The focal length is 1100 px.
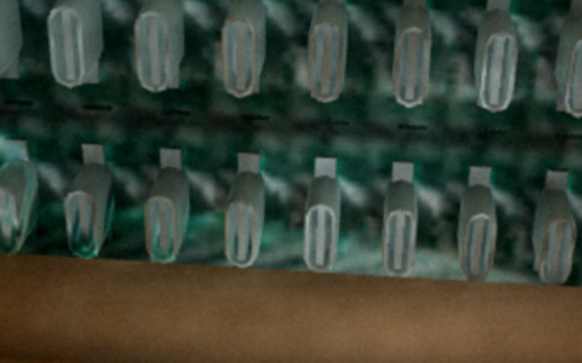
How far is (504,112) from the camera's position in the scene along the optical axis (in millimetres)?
103

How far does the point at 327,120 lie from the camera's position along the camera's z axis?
0.348ft

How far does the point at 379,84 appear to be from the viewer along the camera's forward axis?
0.338ft

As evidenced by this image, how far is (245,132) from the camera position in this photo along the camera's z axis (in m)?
0.107

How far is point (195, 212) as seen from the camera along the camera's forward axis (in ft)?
0.367

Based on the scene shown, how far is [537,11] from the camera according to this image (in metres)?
0.098

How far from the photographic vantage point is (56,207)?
0.113 m

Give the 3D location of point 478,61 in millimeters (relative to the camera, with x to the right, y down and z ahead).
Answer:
(17, -11, 97)

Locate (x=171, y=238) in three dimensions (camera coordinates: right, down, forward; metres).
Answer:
(-0.012, 0.006, 0.109)

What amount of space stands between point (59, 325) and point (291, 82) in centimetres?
4.7

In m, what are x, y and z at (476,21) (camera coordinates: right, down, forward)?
(0.017, -0.015, 0.099)

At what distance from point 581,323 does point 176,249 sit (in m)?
0.049

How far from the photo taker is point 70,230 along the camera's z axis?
0.107 m

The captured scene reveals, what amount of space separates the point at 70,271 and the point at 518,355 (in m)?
0.053

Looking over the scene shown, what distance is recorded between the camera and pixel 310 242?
10.6 centimetres
